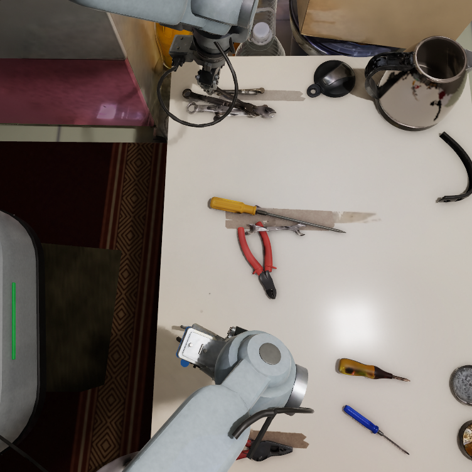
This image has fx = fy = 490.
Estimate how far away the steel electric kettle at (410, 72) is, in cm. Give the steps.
Actual size ≈ 17.7 cm
Endpoints: (381, 53), (456, 103)
Size in pixels = √((456 − 381)² + (103 − 53)²) = 90 px
Distance = focal length × actual size / size in pixels = 490 × 17.7 / 90 = 96.4 cm
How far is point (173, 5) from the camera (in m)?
0.637
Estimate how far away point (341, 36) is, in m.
1.041
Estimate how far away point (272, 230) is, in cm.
98.4
